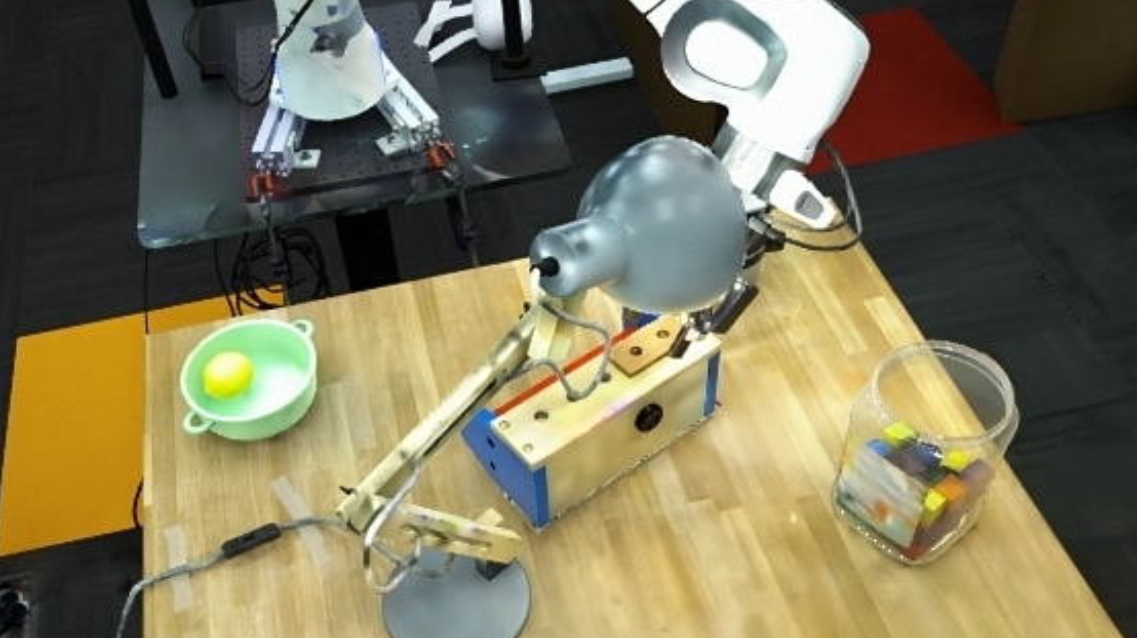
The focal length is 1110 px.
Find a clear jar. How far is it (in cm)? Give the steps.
Pixel: (926, 396)
Edge pixels: (877, 547), (965, 347)
Span in pixels = sqrt((965 - 877)**2 + (547 - 347)**2) = 219 px
Real span ~ 21.2 cm
Depth = focal length * real span / span in pixels = 1110 * 21.2 / 219 = 107.5 cm
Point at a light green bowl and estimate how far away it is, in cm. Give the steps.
Pixel: (267, 396)
Edge pixels: (181, 379), (316, 379)
Span in pixels = 316 - 181 = 135 px
Real span ~ 15.7 cm
Depth = focal length * real span / span in pixels = 1110 * 15.7 / 135 = 129.1 cm
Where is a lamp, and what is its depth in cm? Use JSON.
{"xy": [468, 602], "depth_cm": 109.6}
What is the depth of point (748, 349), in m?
1.296
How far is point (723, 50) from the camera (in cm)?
98.2
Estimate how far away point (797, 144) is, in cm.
101.1
